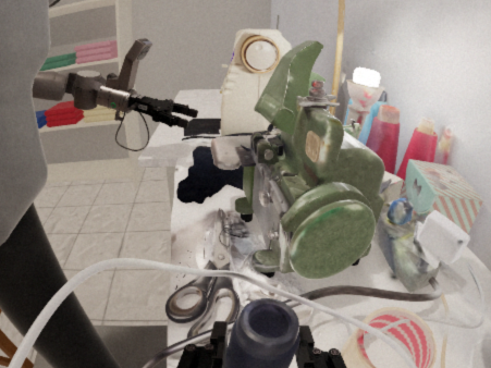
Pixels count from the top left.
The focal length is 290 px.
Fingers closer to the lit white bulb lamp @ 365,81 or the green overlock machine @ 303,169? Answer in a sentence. For the green overlock machine @ 303,169 versus the lit white bulb lamp @ 365,81, the item nearer the tool tip is the green overlock machine.
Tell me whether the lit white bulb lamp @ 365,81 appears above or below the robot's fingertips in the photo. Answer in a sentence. The lit white bulb lamp @ 365,81 appears above the robot's fingertips in the photo.
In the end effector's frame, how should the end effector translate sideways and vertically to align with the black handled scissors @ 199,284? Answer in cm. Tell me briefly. It's 6.8 cm left and 5.2 cm down.
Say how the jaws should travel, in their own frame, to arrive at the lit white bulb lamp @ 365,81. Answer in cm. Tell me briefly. Move 18.5 cm right, 22.4 cm up and 31.7 cm forward.
